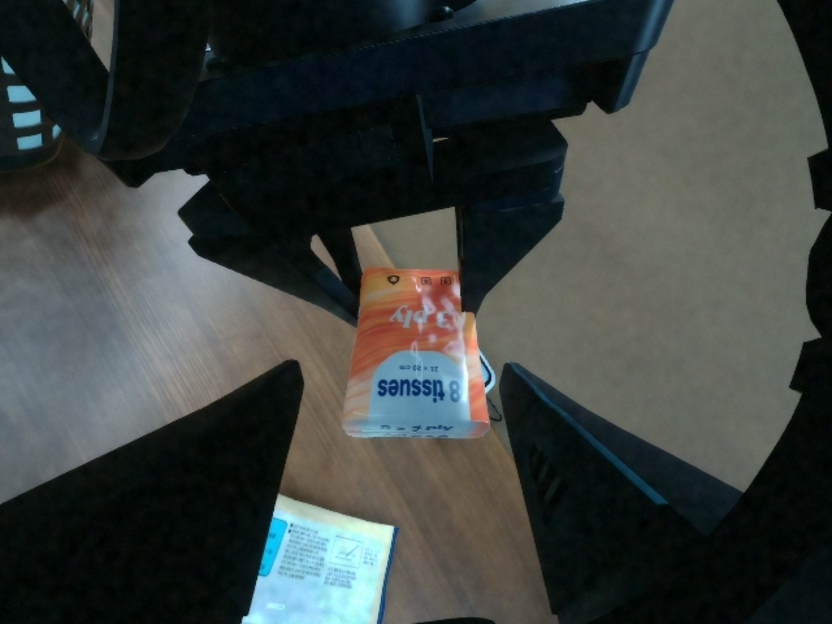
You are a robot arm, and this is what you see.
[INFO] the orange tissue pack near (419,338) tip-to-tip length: 2.8 inches
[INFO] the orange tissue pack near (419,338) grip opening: 1.9 inches
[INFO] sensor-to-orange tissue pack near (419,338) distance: 4.2 inches
